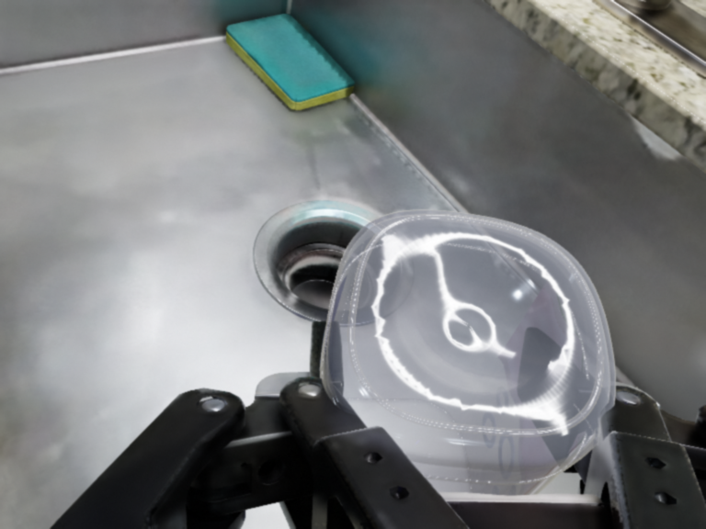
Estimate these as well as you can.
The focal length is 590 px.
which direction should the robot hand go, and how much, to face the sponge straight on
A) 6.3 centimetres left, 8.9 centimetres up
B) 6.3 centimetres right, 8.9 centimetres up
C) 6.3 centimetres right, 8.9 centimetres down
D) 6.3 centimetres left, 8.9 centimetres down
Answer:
A
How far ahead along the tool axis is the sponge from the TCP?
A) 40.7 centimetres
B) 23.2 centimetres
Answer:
A
